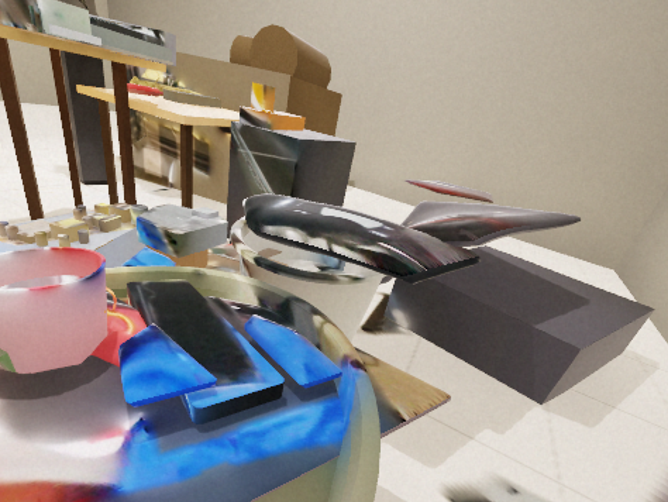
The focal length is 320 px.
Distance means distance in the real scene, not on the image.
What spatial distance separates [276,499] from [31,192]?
0.785 m

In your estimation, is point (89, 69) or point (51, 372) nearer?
point (51, 372)

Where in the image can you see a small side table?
(147, 106)

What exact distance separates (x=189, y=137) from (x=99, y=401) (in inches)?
26.37

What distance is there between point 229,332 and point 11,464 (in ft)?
0.615

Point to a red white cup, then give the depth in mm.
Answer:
(48, 295), 275 mm

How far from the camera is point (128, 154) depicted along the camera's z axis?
83.2cm

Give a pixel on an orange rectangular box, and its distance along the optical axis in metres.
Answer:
(260, 105), 0.816 metres

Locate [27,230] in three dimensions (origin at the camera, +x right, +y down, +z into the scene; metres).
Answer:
(-0.416, -0.025, 0.446)

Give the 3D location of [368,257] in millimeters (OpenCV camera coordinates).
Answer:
(51, 12, 463)

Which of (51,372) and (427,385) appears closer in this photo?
(51,372)

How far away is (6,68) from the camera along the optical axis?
592 mm

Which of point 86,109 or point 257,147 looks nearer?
point 257,147

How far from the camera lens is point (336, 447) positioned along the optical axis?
28.7 centimetres

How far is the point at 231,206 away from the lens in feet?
2.932

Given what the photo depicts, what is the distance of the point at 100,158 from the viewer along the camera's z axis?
4.421 ft

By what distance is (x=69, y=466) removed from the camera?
0.230 metres

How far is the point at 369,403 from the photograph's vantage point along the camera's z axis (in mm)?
291

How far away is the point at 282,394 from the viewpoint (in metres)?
0.326

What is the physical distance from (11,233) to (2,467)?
0.333 m
